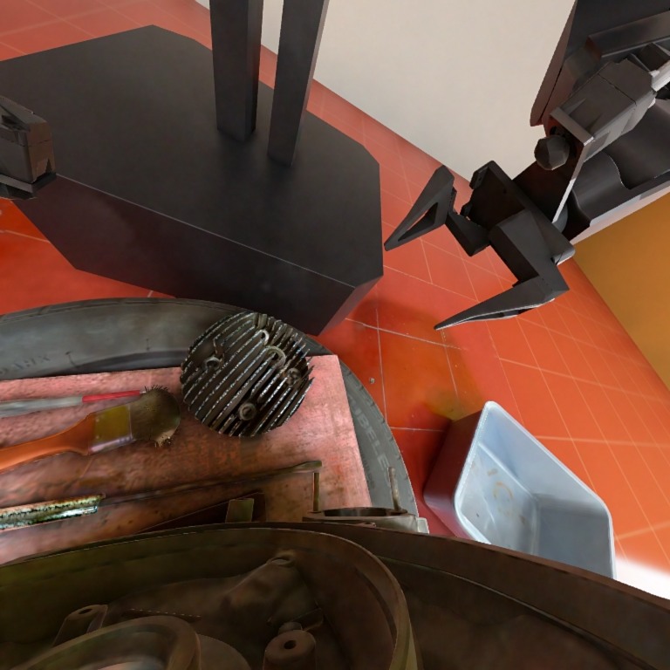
[request] What's the camera's distance to the surface at (249, 123) in centimeters?
[reply] 40.2
[request] Quick one: depth of the surface at (92, 612) in centimeters?
[reply] 8.1
[request] So how far away from us is the flat screwdriver at pixel (92, 508) in this picture in centimeters?
[reply] 15.3
[request] What's nearer the camera in this picture, the paint brush at pixel (162, 413) or the surface at (319, 538)?
[reply] surface at (319, 538)
[request] Say the depth of the surface at (548, 534). Use centimeters.
[reply] 52.1
[request] What depth does the camera see the surface at (257, 198) at in centimeters?
[reply] 35.7
[request] Where along the depth axis is the surface at (251, 386), counting from the camera in centimeters?
[reply] 21.8
[request] What's the distance to the surface at (565, 72) from the camera position in centimeters?
[reply] 25.8
